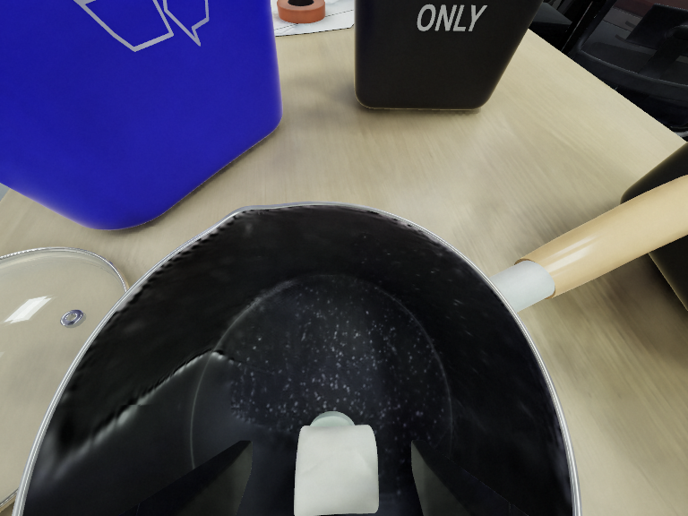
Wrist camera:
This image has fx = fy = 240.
What's the as-the-crow-flies distance from point <137, 442> to the marshmallow at <325, 487>?
Answer: 84 mm.
camera distance: point <630, 193> less than point <556, 270>? Return a boolean.
Answer: False
What depth does the camera see the marshmallow at <325, 487> at?
Answer: 83 mm.
distance camera point <243, 10>
Answer: 176 mm.
Need depth of point <137, 442> from the camera.
Answer: 102 mm.
Please tell me the depth of point <139, 129> as seen from the camera.
Answer: 161 mm.
Depth to point <610, 248>, please.
Answer: 104 mm.
what depth is point <300, 340> at
Answer: 158 mm.
